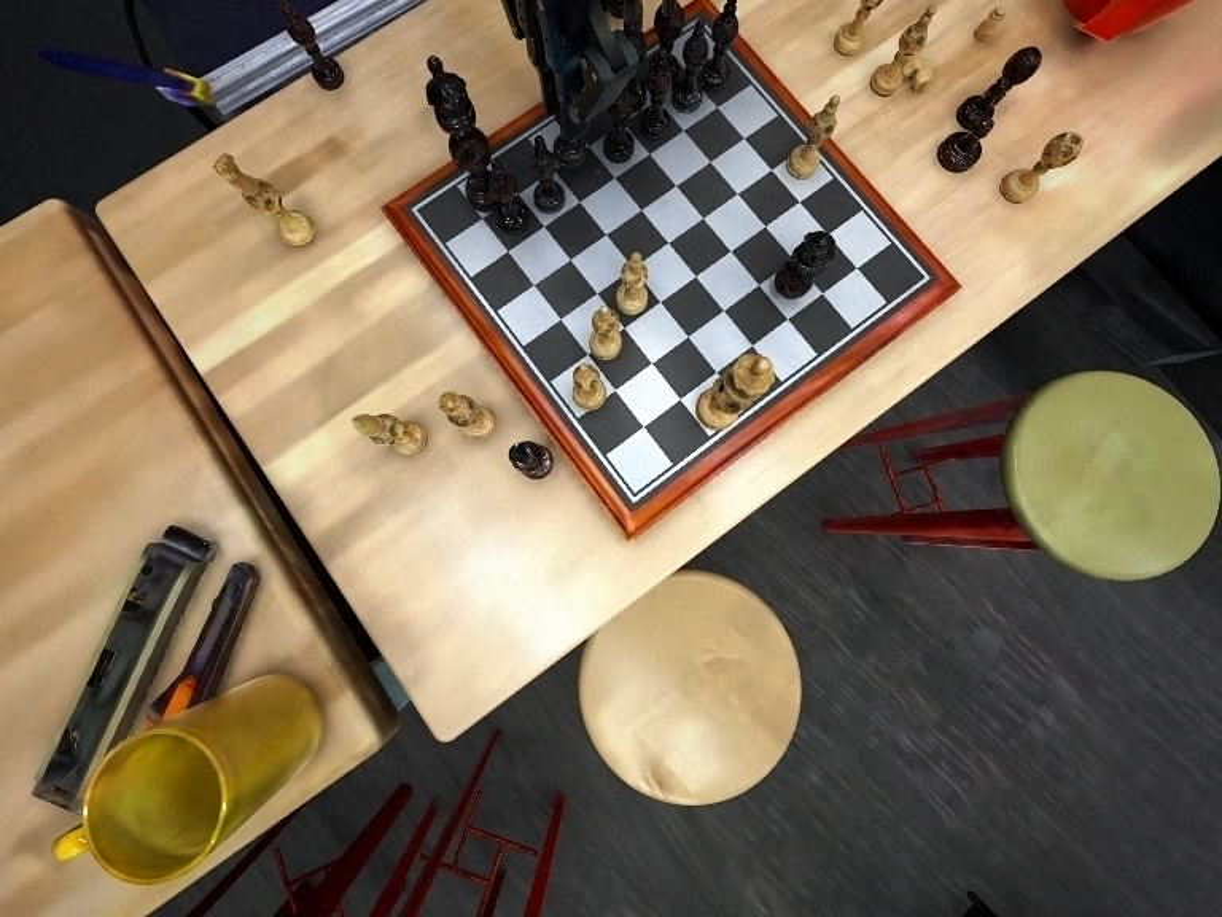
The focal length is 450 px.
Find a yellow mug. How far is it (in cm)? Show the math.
Position in the image: (140, 830)
Opposite edges: (142, 730), (235, 832)
Apparent size = √((235 − 142)² + (832 − 730)²) = 138 px
Real size ≈ 8.5 cm
Distance = focal length × real size / apparent size = 450 × 8.5 / 138 = 27.7 cm
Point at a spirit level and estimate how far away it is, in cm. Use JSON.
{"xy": [137, 645], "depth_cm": 36.1}
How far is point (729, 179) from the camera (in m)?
0.406
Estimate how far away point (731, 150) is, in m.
0.409
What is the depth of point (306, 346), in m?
0.406
